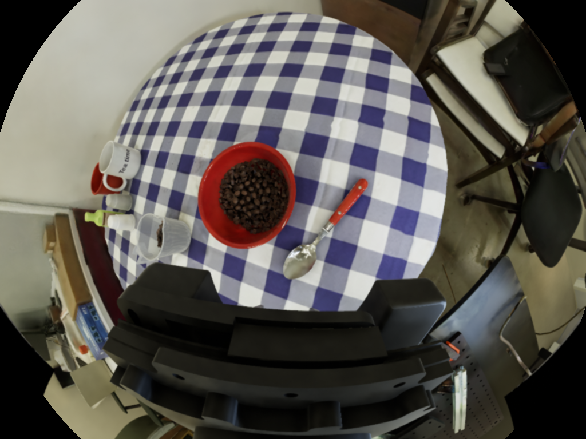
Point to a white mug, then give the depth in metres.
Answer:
(121, 155), 0.369 metres

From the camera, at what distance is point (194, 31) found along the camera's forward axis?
20.24 inches

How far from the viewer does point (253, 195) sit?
0.336 m

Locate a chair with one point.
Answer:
(440,95)

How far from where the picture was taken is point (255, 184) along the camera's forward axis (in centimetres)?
34.3

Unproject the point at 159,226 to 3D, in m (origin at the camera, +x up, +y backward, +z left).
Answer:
(-0.014, -0.357, 0.263)

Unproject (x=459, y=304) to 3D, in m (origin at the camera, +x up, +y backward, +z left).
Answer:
(-0.142, -0.255, -0.279)

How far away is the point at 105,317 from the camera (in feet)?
1.604

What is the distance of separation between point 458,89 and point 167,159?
978mm

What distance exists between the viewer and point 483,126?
0.512 meters

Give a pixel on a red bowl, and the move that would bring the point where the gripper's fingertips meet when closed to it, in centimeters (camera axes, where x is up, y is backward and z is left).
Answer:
(208, 187), offset (12.4, -17.9, 13.7)

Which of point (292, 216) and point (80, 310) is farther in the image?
point (80, 310)

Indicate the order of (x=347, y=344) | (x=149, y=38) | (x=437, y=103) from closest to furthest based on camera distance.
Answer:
(x=347, y=344)
(x=149, y=38)
(x=437, y=103)

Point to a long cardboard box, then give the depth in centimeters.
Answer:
(77, 290), 46.9 centimeters

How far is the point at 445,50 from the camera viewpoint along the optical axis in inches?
15.80

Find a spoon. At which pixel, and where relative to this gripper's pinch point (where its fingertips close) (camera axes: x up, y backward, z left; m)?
[296, 259], offset (0.008, -0.177, -0.010)

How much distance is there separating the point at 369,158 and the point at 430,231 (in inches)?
6.14

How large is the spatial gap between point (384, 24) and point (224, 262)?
110.6cm

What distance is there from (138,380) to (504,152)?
0.969 metres

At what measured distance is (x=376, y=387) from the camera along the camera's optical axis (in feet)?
0.086

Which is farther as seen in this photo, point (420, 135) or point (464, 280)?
point (464, 280)

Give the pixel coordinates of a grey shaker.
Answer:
[123, 199]

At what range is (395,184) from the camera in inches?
12.06
